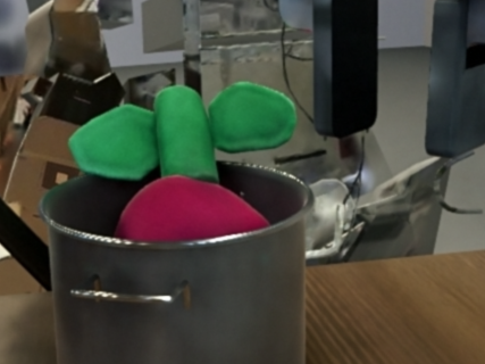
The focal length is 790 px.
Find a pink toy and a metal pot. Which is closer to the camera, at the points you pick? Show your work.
Pink toy: pixel (178, 114), depth ≈ 30.5 cm
Metal pot: pixel (142, 342), depth ≈ 24.0 cm
Compare the depths: 24.0 < 30.5
Closer to the camera: metal pot
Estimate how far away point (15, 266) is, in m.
1.511
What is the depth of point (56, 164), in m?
1.703
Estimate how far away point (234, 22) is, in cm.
151.9
